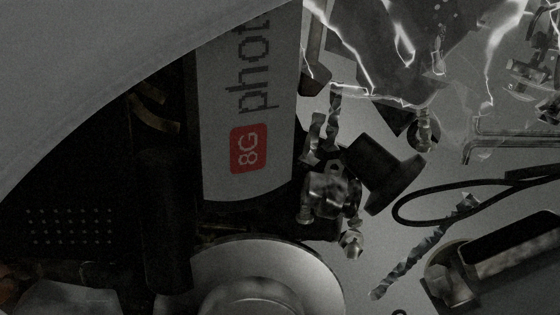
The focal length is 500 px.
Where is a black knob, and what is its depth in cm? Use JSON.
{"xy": [394, 175], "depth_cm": 9.7}
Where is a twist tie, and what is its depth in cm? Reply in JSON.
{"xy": [559, 171], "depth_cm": 10.8}
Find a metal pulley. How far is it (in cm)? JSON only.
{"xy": [298, 304], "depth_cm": 10.7}
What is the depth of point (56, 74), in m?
0.04
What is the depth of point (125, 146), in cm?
8.9
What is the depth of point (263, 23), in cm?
7.8
